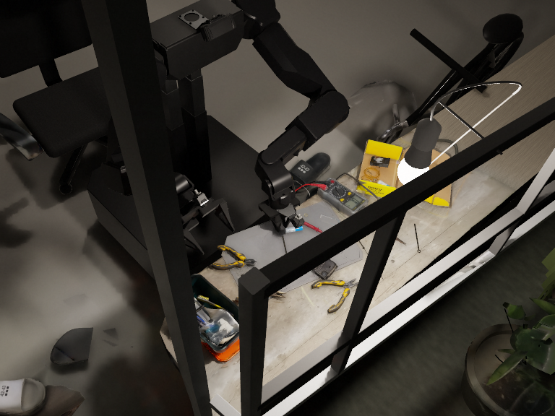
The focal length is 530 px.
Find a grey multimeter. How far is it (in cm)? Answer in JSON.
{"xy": [349, 207], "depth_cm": 154.8}
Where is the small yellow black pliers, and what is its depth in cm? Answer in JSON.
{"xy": [340, 284], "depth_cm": 142.2}
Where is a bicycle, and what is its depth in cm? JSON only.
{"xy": [501, 26], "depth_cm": 212.7}
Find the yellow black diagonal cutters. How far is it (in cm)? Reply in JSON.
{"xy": [240, 258], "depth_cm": 145.5}
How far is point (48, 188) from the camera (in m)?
2.296
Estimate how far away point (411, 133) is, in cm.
181.8
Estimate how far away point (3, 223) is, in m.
2.172
